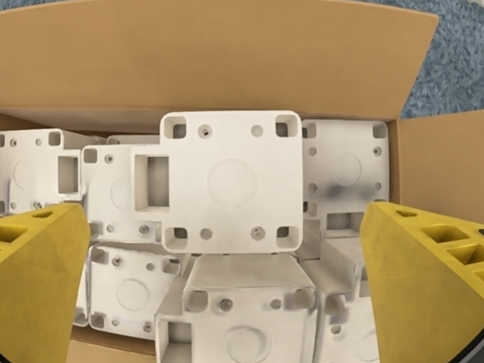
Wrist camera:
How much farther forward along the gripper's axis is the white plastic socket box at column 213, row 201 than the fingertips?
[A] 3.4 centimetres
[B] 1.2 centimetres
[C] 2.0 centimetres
A
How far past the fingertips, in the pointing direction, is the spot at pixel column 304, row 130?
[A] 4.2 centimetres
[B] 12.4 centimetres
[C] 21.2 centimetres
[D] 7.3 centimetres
B
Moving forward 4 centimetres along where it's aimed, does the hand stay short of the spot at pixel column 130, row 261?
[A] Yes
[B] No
A
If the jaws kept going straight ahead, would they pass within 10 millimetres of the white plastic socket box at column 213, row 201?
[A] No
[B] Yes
A
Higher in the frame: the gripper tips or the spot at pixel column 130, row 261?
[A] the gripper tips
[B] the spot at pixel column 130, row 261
A
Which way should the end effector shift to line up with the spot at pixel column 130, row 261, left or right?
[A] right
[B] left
B
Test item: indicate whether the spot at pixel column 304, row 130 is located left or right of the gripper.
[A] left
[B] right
B
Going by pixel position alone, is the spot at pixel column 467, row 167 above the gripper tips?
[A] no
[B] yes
B
